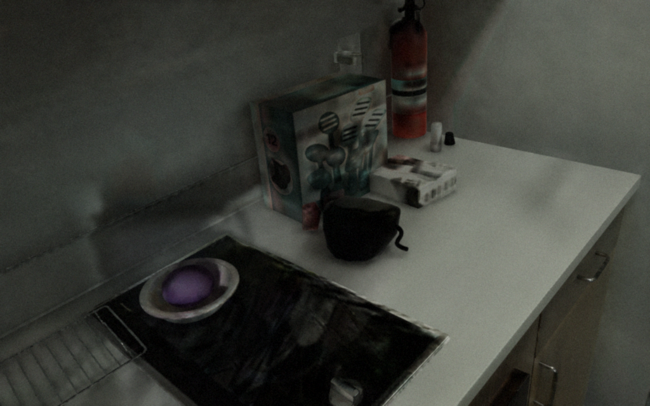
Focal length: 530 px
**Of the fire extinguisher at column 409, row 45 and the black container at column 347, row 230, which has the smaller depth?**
black container

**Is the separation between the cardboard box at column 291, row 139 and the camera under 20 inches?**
No

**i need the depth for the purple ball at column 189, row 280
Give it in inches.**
32.5

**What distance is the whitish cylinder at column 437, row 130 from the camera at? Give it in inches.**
51.4

